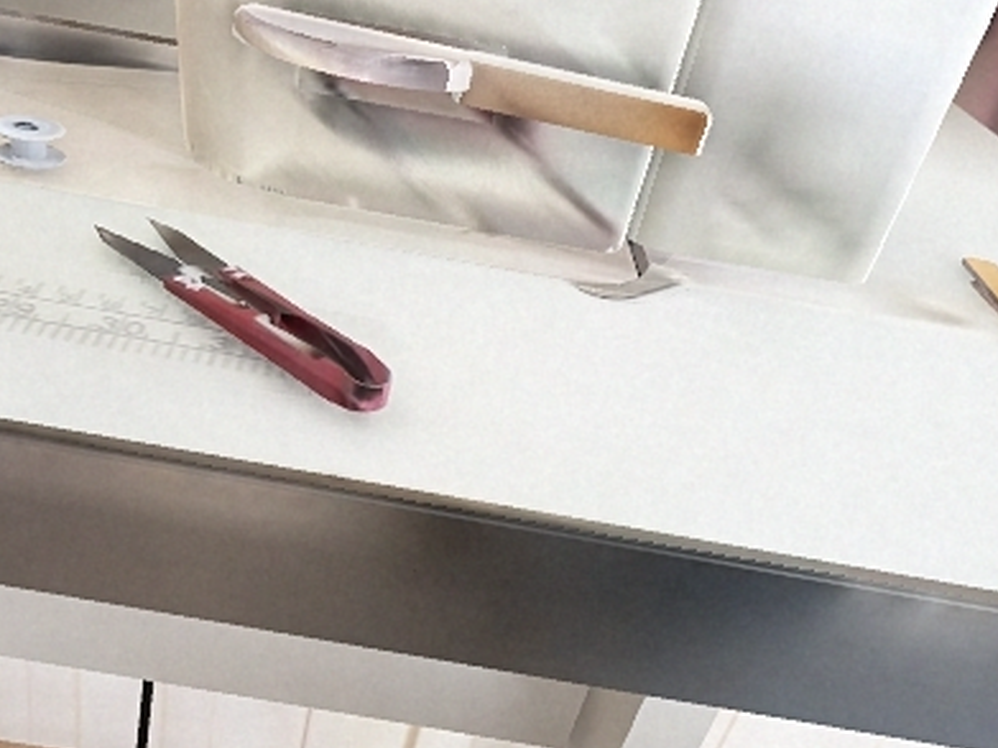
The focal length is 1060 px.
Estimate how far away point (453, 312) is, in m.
0.275
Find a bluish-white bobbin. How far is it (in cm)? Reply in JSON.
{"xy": [26, 126], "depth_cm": 31.3}
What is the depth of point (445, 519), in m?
0.207
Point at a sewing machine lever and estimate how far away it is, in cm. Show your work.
Position in the image: (519, 98)
Edge pixels: (234, 25), (709, 129)
Apparent size = sqrt((709 - 234)^2 + (129 - 25)^2) = 486 px
Physical size: about 12.9 cm
Distance = focal length * physical size / apparent size = 1060 * 12.9 / 486 = 28.1 cm
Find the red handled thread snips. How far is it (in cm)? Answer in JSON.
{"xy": [274, 315], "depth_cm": 24.8}
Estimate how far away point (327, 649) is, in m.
0.665
